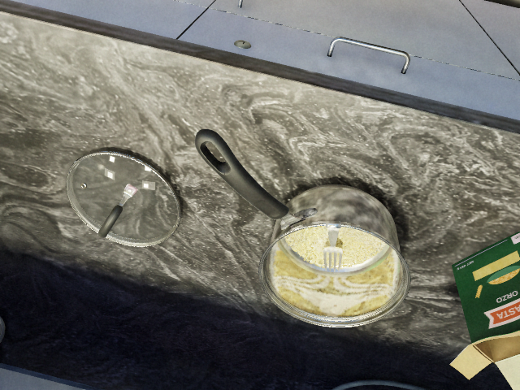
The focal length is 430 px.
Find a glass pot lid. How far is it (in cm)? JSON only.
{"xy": [140, 195], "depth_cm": 58.1}
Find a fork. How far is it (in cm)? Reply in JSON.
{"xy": [333, 230], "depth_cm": 48.6}
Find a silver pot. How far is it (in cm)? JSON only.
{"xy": [338, 306], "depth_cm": 57.7}
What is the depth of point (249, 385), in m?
0.816
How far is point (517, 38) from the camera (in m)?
0.835
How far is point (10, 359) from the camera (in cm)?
77.6
